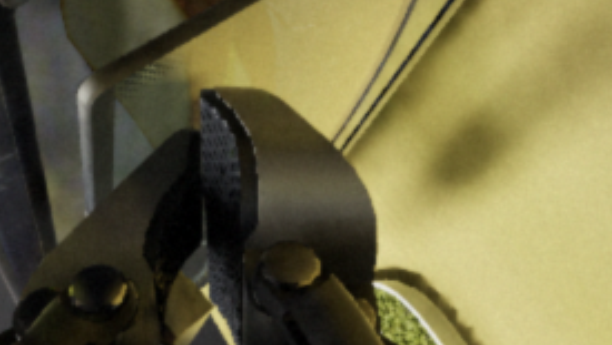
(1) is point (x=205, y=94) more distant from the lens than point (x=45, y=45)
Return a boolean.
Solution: False
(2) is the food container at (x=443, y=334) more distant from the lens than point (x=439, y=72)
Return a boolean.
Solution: True
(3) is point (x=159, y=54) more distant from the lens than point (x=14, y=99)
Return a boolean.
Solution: False
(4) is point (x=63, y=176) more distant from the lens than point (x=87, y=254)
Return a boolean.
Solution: True
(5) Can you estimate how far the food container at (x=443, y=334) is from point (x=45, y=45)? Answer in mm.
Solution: 303
